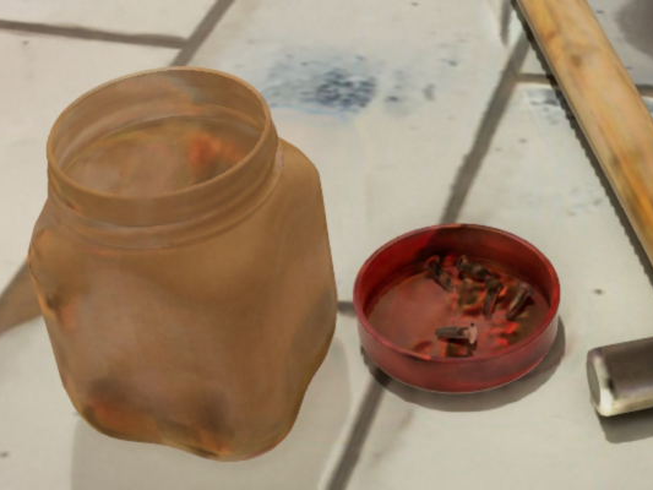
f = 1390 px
**Question:** Where along the depth axis is the orange-brown jar at pixel (241, 275), counting from the camera? Answer in a sentence.
**Answer:** Its depth is about 35.8 cm.

**Question:** I'm trying to figure out if the small metal fastener at pixel (433, 265) or point (305, 93) is closer to the camera. Which? Answer in a sentence.
**Answer:** Pretty sure it's the small metal fastener at pixel (433, 265).

**Question:** Distance of point (566, 279) from the lens? Answer in a sentence.
**Answer:** Point (566, 279) sits about 44.9 cm away.

**Question:** Measure the orange-brown jar at pixel (241, 275) to the small metal fastener at pixel (433, 265), straight line. Tell me briefly.
**Answer:** approx 10.8 cm

**Question:** In terms of distance from the camera, does point (496, 429) exceed point (316, 26)?
**Answer:** no

**Question:** Need depth of point (565, 65) from the camera. Answer in a sentence.
**Answer:** That's 51.4 cm.

**Question:** Say the depth of point (339, 86). Tell me briefly.
**Answer:** Roughly 54.5 cm.

**Question:** What's the camera's distance to point (6, 134)? Answer in a sentence.
**Answer:** It's about 53.9 cm away.

